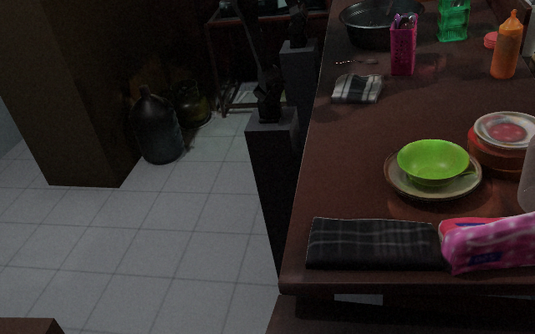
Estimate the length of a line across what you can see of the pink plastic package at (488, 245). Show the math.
Physical span ≈ 9.3 cm
Endpoints: (486, 217), (490, 268)
Span in the image = √((490 - 486)² + (268 - 217)²) = 51 px
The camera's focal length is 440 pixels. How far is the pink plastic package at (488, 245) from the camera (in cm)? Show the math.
Depth = focal length · physical span / span in the image = 440 · 9.3 / 51 = 80.2 cm
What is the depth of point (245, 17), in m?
1.14
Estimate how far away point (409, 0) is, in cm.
169.7
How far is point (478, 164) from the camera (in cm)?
97.0
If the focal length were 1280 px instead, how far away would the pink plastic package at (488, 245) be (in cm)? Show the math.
Depth = focal length · physical span / span in the image = 1280 · 9.3 / 51 = 233.4 cm
